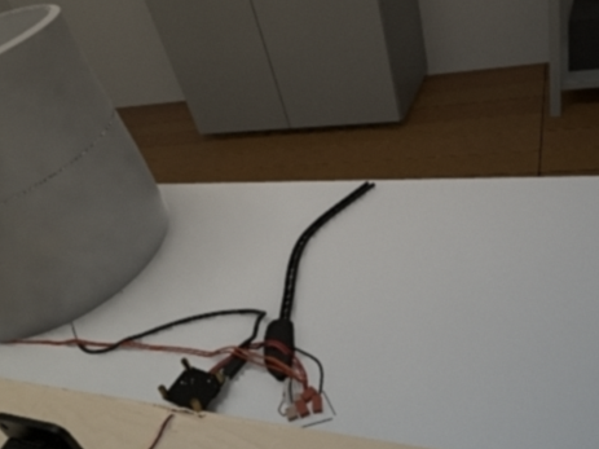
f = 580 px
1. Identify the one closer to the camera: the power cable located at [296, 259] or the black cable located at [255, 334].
The nearer one is the black cable.
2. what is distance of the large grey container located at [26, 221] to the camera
Estimated at 47.5 centimeters.
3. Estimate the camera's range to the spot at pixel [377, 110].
The spot at pixel [377, 110] sits about 211.9 centimeters away.
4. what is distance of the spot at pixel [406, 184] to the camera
The depth is 56.6 centimeters.
